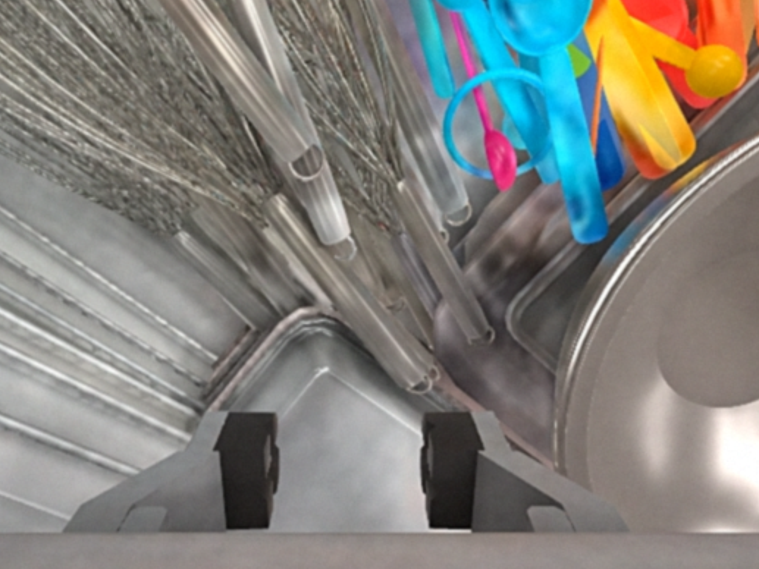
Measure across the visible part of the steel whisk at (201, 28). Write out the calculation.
True size ~ 1.5 cm
Opposite edges: (186, 40), (223, 13)
Apparent size = sqrt((223 - 186)**2 + (40 - 13)**2) = 46 px
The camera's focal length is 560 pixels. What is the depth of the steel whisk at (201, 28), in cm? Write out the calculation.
Depth = focal length * true size / apparent size = 560 * 1.5 / 46 = 18.3 cm
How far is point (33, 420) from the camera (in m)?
0.22
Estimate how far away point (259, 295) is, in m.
0.31
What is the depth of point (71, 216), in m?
0.33
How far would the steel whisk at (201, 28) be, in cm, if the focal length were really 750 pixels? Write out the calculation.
Depth = focal length * true size / apparent size = 750 * 1.5 / 46 = 24.5 cm
